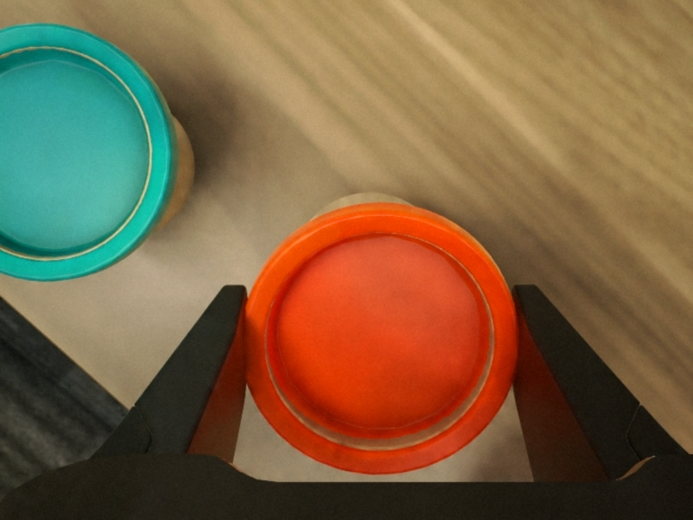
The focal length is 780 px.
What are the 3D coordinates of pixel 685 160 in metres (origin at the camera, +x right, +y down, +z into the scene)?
(0.090, -0.026, 0.208)

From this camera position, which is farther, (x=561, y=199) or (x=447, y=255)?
(x=561, y=199)

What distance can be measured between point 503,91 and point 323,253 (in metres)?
0.089

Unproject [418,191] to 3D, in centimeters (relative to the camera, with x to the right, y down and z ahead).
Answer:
(1.9, -1.8, 20.9)

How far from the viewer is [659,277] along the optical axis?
8.27 inches

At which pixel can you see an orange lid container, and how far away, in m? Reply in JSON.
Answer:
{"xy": [443, 425], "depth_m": 0.148}

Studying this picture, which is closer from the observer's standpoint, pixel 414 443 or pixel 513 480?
pixel 414 443

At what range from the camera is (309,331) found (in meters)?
0.147

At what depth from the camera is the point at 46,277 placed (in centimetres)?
15.5

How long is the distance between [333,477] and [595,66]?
13.0 centimetres

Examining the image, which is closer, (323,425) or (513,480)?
(323,425)

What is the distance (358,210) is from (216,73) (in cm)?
9.0

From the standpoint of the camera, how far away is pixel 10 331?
128.6cm

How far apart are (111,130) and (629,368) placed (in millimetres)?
145

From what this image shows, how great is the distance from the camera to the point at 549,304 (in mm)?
138

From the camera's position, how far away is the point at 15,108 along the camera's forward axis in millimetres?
159

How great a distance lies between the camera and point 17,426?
1.296m

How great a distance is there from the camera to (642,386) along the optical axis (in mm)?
212
